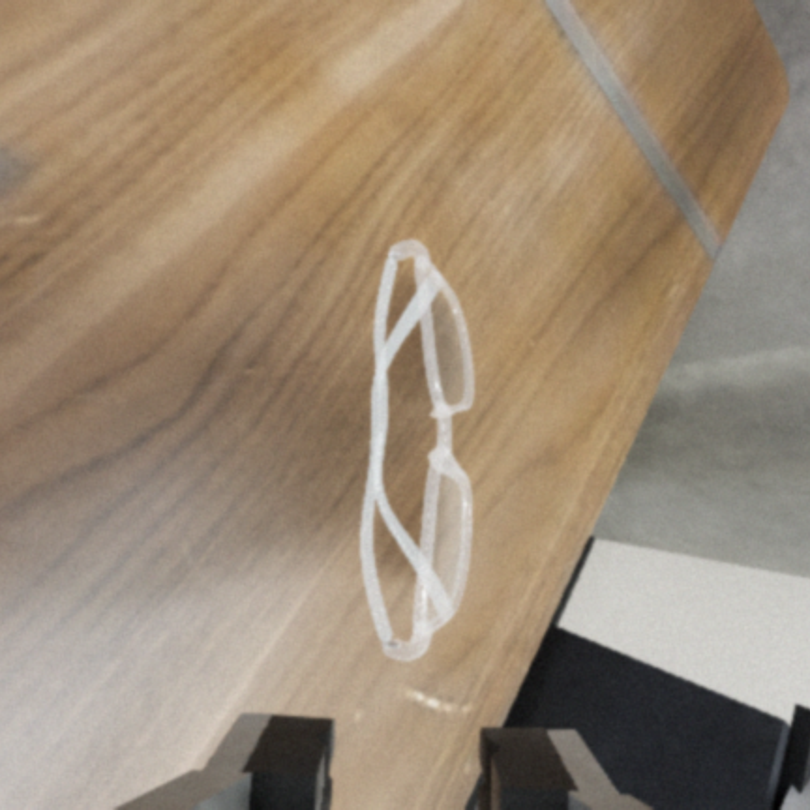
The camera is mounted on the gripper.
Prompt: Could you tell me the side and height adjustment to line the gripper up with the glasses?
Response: Right: 1.3 cm / up: 4.5 cm

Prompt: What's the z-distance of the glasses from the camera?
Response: ~15.7 cm

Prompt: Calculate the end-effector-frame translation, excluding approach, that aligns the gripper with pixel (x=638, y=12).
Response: Right: 14.4 cm / up: 32.5 cm

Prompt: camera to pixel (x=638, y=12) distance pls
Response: ~29.5 cm

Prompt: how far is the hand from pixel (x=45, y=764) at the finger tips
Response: ~11.4 cm

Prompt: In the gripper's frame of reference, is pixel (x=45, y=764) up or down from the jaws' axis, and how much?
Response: Down: 3.1 cm

